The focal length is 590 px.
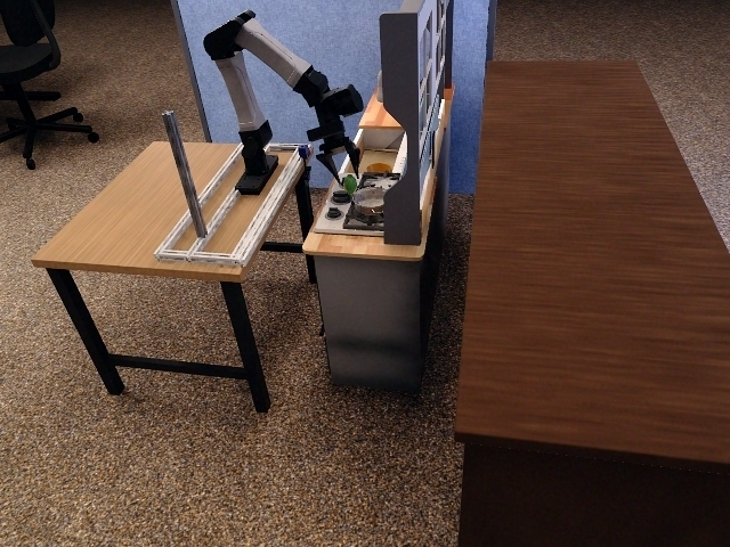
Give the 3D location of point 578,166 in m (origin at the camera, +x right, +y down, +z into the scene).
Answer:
(0.491, -0.245, 1.344)

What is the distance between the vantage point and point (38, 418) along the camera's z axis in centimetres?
173.5

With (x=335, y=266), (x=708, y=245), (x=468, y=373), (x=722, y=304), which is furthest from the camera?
(x=335, y=266)

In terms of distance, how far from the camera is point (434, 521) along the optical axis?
1.407 metres

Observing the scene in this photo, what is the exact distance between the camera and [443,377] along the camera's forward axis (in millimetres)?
1759

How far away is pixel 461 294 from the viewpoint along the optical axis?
2.052m

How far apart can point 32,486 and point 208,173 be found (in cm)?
97.7

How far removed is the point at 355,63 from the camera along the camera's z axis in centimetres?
225.4

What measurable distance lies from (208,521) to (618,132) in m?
1.405

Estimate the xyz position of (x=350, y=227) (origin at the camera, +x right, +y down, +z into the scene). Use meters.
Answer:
(-0.035, -0.114, 1.440)

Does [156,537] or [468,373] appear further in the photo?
[156,537]

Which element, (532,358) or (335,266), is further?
(335,266)

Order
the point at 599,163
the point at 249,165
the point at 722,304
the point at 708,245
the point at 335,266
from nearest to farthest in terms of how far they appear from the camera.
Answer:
the point at 722,304, the point at 708,245, the point at 599,163, the point at 335,266, the point at 249,165

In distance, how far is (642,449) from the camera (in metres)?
0.758

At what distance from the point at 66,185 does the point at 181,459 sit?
1.873 metres

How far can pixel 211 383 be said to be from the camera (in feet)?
5.907

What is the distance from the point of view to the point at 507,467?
85.1 centimetres

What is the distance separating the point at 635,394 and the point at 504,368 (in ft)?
0.600

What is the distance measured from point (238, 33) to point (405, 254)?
66.9 cm

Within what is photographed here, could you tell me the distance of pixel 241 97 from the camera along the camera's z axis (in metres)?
1.530

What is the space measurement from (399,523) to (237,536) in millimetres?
391

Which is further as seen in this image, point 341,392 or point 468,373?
point 341,392

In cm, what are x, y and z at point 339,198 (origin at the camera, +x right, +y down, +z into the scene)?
(-6.7, -19.6, 154.0)
